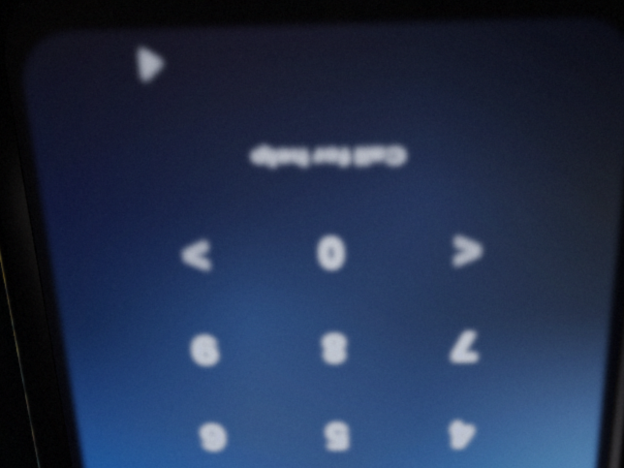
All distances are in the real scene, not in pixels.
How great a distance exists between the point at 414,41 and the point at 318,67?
0.42 inches

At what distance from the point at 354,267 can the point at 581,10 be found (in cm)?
3.8

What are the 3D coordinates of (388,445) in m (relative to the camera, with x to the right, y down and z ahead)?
(0.010, 0.027, 0.111)

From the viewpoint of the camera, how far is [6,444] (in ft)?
0.414

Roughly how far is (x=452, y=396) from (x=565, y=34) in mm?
46

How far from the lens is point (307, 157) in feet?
0.323

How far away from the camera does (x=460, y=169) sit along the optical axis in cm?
9.8

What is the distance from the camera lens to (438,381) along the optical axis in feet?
0.354

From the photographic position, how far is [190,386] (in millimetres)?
110

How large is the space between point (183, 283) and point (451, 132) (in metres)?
0.037

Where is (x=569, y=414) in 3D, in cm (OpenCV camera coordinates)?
(3.3, 2.3, 10.9)

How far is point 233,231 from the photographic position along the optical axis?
0.334 feet

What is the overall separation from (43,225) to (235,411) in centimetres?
3.3

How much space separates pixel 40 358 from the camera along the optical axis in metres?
0.108

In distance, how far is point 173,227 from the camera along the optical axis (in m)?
0.102

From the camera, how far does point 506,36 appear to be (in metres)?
0.093

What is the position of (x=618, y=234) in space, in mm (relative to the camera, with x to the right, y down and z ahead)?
(36, 0, 100)

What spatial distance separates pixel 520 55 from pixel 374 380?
1.70 inches
